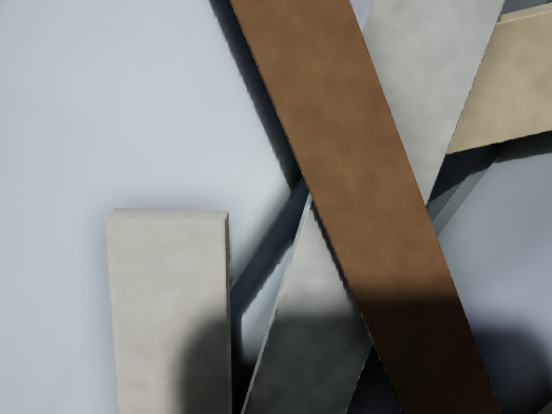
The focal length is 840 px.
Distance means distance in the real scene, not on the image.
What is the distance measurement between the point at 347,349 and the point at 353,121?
0.084 feet

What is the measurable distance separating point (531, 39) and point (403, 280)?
2.4cm

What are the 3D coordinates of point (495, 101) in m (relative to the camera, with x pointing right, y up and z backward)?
(0.020, 0.010, -0.080)

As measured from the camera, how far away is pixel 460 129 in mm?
81

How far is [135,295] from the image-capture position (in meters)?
0.084

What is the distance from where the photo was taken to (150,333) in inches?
3.35

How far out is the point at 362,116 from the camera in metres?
0.074

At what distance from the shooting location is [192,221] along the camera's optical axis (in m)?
0.081

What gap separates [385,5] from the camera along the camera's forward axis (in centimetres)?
7.3

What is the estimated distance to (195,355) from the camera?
86 millimetres

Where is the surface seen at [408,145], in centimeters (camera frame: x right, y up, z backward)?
(1.2, 0.6, -7.8)

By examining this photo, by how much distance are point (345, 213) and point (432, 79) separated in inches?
0.55

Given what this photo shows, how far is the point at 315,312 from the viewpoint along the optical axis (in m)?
0.085

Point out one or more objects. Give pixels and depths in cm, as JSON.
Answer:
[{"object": "pale grey bar", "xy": [168, 401], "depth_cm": 8.8}, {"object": "brown bar", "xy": [274, 12], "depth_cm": 7.0}]

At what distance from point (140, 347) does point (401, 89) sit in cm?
3.7
